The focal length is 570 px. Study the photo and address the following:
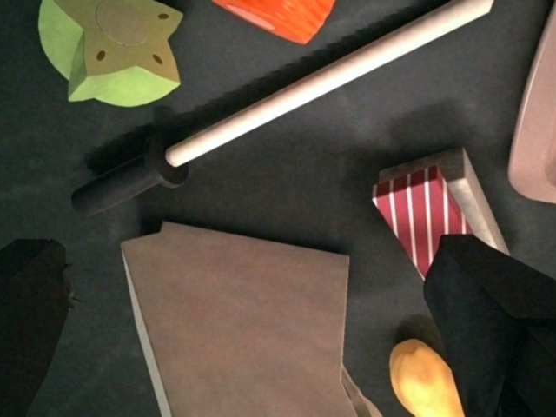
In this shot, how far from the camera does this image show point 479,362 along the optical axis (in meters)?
0.08

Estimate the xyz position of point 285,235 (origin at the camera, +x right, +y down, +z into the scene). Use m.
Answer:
(0.004, 0.013, 0.280)

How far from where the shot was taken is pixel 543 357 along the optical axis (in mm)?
63

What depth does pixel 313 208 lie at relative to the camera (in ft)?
0.86

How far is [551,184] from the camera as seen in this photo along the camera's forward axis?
8.42 inches

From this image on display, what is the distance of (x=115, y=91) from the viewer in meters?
0.20

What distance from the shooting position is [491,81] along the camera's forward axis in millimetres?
202

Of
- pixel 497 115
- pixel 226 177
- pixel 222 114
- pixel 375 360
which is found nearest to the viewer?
pixel 497 115

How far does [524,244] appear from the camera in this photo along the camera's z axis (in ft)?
0.84

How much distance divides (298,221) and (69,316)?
188 mm

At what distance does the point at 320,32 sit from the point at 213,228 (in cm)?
12.1

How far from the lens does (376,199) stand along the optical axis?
0.21m

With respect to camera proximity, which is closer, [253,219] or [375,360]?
[253,219]

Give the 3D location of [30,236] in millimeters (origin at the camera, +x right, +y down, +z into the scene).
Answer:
(-136, 16, 317)

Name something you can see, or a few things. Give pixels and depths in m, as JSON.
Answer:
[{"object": "dark handled utensil", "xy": [99, 192], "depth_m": 0.250}]

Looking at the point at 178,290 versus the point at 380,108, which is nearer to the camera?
the point at 380,108

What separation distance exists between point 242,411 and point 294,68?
13.1 cm

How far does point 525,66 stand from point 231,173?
12.7 centimetres
